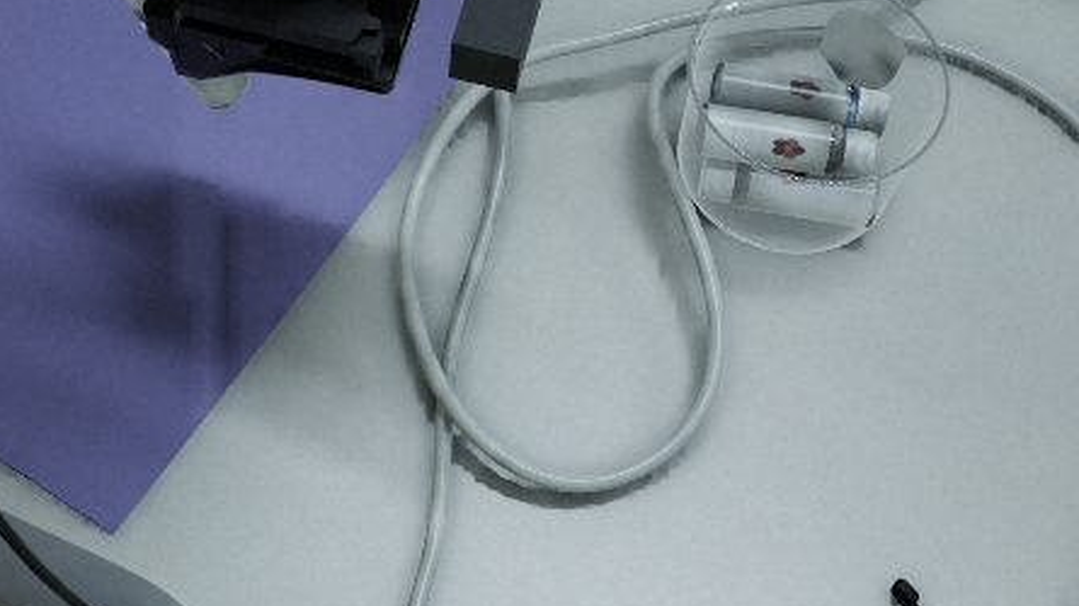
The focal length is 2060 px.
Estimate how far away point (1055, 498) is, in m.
0.873
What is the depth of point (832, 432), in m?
0.888
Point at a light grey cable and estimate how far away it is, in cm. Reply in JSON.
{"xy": [495, 202], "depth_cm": 93.6}
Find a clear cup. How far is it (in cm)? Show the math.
Location: (786, 30)
Endpoints: (693, 30), (899, 180)
Apparent size = √((899 - 693)² + (180 - 30)²) = 255 px
Real size ≈ 11.0 cm
Depth = focal length × real size / apparent size = 2060 × 11.0 / 255 = 88.9 cm
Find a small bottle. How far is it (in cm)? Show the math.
Location: (871, 115)
Endpoints: (713, 79), (887, 114)
Apparent size = √((887 - 713)² + (114 - 79)²) = 177 px
Real size ≈ 7.8 cm
Depth = focal length × real size / apparent size = 2060 × 7.8 / 177 = 90.8 cm
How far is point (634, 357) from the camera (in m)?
0.907
